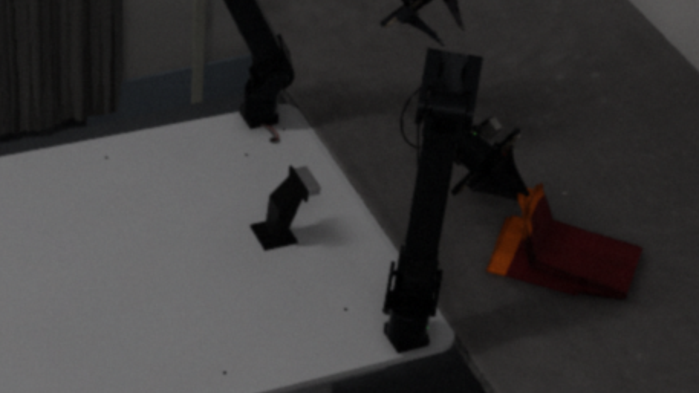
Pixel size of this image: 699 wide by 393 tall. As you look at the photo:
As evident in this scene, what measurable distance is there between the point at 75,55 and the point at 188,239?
1.41 meters

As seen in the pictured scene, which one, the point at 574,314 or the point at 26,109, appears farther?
the point at 26,109

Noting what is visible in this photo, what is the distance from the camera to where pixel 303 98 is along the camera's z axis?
3.36 m

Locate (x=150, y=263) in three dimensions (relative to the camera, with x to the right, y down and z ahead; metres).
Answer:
(-0.320, 0.108, 2.972)

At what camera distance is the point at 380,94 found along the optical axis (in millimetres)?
3395

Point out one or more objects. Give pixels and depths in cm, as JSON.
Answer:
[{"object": "dark red garment", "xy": [589, 269], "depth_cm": 303.1}]

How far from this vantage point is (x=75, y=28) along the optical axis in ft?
14.04

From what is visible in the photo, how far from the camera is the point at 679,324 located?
297.3 centimetres

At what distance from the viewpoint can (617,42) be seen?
3.59m

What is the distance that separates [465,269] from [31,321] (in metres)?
0.71

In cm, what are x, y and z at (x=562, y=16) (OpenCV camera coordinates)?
(41.9, -35.6, 364.4)

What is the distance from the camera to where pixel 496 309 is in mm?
2967

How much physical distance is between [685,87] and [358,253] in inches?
32.19

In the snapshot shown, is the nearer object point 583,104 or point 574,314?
point 574,314

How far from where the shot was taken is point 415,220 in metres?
2.79

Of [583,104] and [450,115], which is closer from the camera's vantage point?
[450,115]

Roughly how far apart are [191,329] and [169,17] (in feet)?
5.49

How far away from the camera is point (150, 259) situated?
2.98 metres
